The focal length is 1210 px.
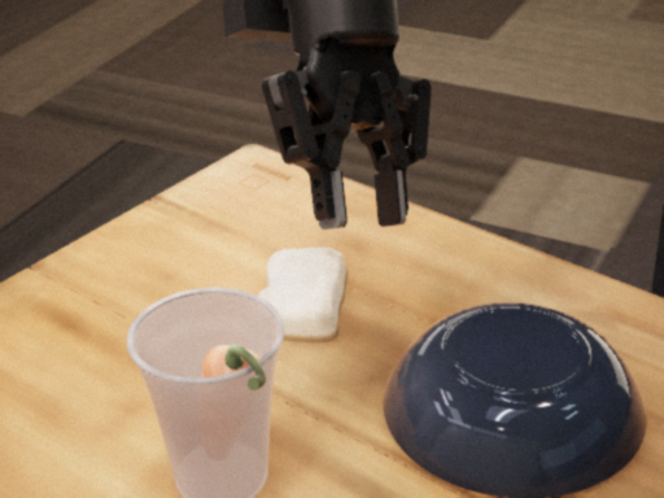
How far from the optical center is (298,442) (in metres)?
0.902

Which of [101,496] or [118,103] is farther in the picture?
[118,103]

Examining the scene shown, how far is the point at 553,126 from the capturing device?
7.916 feet

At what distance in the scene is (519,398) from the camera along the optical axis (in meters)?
0.854

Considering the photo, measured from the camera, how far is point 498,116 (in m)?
2.458

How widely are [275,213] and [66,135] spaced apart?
4.493 ft

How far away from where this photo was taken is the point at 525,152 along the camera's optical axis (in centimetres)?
232.7

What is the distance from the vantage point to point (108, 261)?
43.99 inches

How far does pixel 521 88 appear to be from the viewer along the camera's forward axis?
2561 mm

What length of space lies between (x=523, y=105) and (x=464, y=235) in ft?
4.641

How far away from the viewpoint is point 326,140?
2.635ft

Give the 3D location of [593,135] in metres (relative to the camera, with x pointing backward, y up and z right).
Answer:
(-2.375, 0.224, 0.515)

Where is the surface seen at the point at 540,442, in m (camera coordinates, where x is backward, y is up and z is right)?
(-0.839, -0.135, 0.145)

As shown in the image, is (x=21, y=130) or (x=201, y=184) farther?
(x=21, y=130)

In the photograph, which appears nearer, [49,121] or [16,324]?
[16,324]

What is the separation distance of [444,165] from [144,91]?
0.718m

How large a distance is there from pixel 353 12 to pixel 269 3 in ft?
0.291

